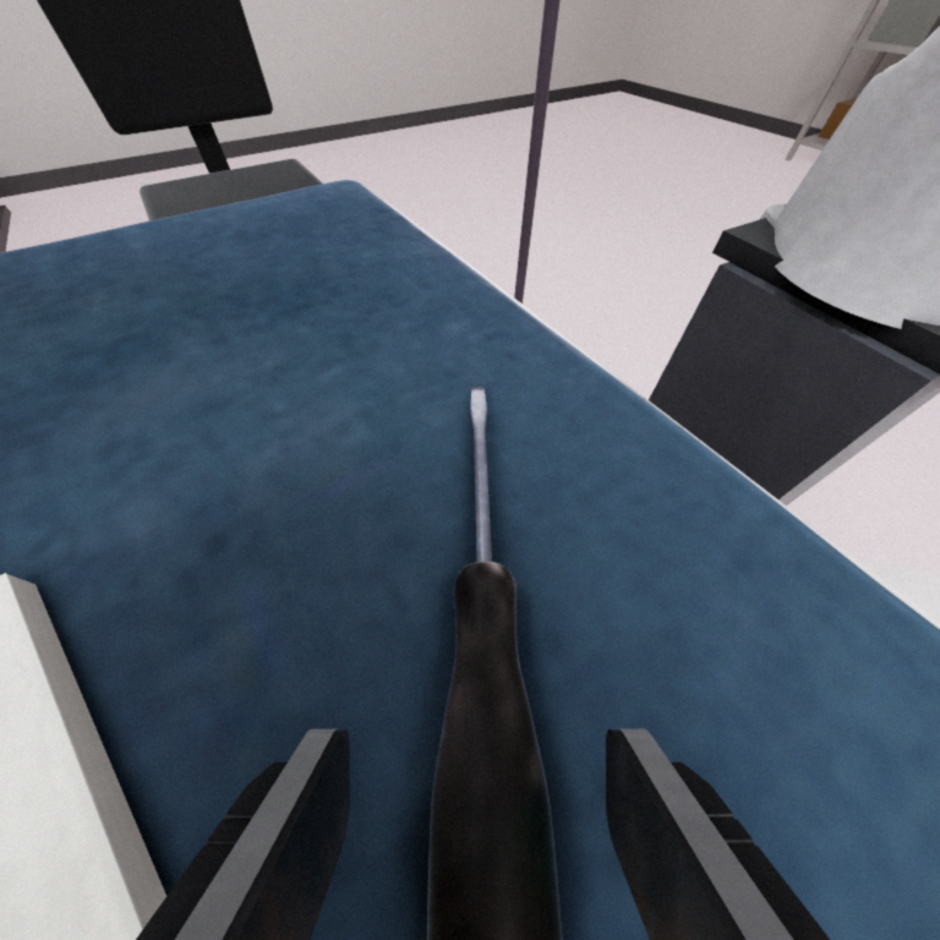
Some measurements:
Looking down the gripper's axis, how far ahead of the tips is pixel (826, 932)?
=> Around 1.7 cm to go.
how far ahead along the gripper direction is pixel (82, 579)
=> That'd be 6.6 cm.
Gripper needs to go left or right to reach pixel (118, 350)?
=> I'm going with left.
